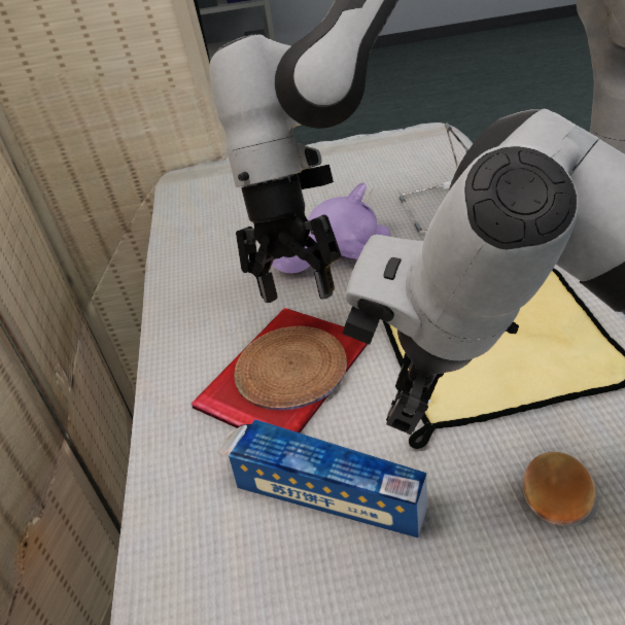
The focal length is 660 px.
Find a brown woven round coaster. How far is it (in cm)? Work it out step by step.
Position in the image: (310, 375)
Endpoints: (234, 368), (345, 368)
Apparent size = 345 − 234 = 111 px
Actual size ≈ 15.6 cm
Depth = focal length × actual size ÷ apparent size = 660 × 15.6 ÷ 111 = 92.8 cm
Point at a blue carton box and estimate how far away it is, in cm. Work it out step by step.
Position in the image: (281, 475)
Endpoints: (220, 445), (427, 507)
Apparent size = √((427 − 220)² + (507 − 445)²) = 216 px
Actual size ≈ 24.0 cm
Depth = focal length × actual size ÷ apparent size = 660 × 24.0 ÷ 216 = 73.3 cm
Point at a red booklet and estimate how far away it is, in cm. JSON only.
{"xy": [228, 410], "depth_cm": 86.3}
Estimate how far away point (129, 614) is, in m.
0.659
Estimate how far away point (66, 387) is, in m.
1.331
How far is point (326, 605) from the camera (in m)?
0.644
